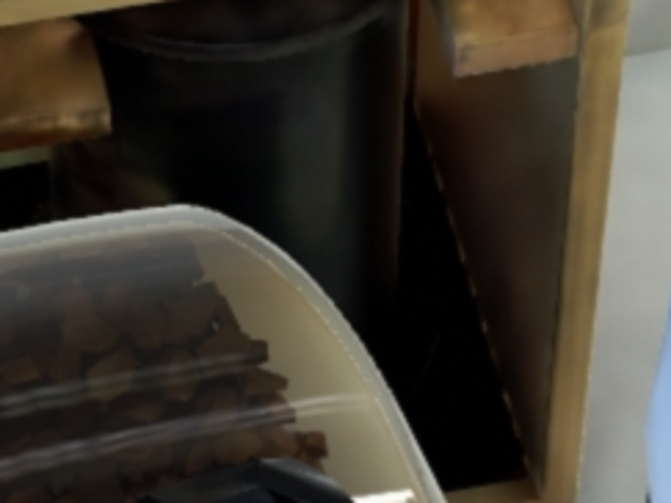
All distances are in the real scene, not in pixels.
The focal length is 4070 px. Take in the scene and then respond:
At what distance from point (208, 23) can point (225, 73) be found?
0.053 feet

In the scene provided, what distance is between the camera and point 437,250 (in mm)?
901

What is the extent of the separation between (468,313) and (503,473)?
4.3 cm

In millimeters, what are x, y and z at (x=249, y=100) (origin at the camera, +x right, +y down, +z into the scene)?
(-16, -28, 760)

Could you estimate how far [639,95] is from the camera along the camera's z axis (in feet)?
3.105

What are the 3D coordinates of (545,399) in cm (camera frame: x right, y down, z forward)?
(4.3, 3.0, 83.7)

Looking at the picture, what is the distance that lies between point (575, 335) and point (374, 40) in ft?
0.284

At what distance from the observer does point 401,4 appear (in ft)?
2.546

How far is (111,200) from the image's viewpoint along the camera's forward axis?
793 millimetres

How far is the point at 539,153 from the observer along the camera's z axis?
0.802 metres

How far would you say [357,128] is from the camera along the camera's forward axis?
2.568ft

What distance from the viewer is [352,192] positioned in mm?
796

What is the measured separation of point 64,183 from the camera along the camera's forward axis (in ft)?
2.649

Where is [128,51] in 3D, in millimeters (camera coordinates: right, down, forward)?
(-38, -37, 755)

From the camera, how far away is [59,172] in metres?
0.808

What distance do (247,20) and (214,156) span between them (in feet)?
0.131
